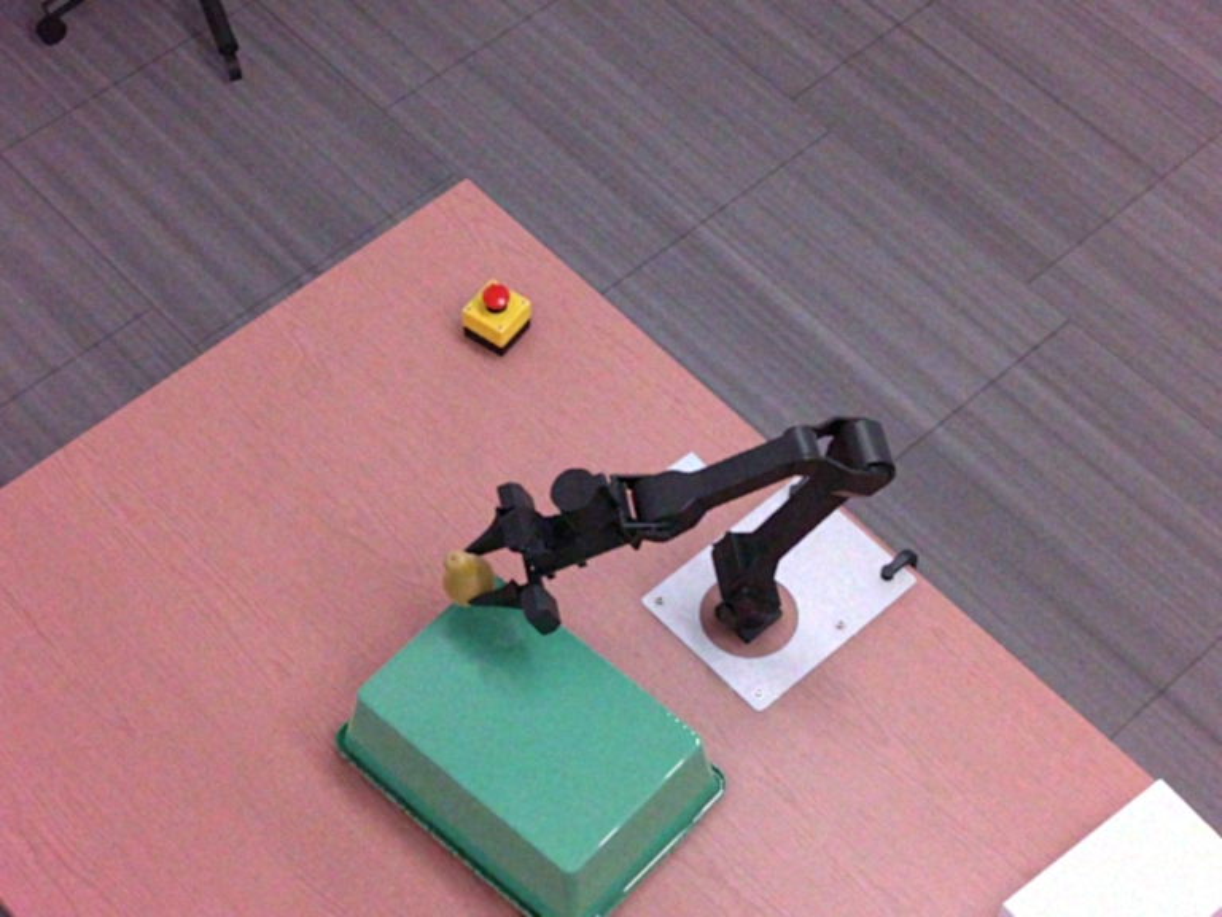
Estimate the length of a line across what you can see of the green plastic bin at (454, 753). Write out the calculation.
Actual size ≈ 40.2 cm
Opposite edges: (404, 646), (658, 864)
Size in the image = sqrt((658 - 404)^2 + (864 - 646)^2) = 335 px
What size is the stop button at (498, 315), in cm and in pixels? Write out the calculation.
Actual size ≈ 8.7 cm
Opposite edges: (480, 345), (513, 291)
Size in the image = sqrt((513 - 480)^2 + (345 - 291)^2) = 63 px
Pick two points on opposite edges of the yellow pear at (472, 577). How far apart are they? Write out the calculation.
Actual size ≈ 6.3 cm
Opposite edges: (442, 577), (494, 577)
Size in the image = 494 - 442 = 52 px
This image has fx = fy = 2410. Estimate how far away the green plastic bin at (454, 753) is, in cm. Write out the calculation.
Depth = focal length * actual size / size in the image = 2410 * 40.2 / 335 = 289.2 cm
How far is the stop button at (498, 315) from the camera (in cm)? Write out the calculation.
Depth = focal length * actual size / size in the image = 2410 * 8.7 / 63 = 332.8 cm
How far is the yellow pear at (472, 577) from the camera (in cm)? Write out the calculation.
Depth = focal length * actual size / size in the image = 2410 * 6.3 / 52 = 292.0 cm
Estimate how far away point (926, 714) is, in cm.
300.7
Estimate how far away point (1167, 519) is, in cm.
406.0
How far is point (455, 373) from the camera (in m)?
3.291
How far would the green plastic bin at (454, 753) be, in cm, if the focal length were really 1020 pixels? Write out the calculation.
Depth = focal length * actual size / size in the image = 1020 * 40.2 / 335 = 122.4 cm
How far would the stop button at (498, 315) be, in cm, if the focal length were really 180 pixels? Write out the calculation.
Depth = focal length * actual size / size in the image = 180 * 8.7 / 63 = 24.9 cm
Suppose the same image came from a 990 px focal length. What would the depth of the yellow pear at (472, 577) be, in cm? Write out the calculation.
Depth = focal length * actual size / size in the image = 990 * 6.3 / 52 = 119.9 cm
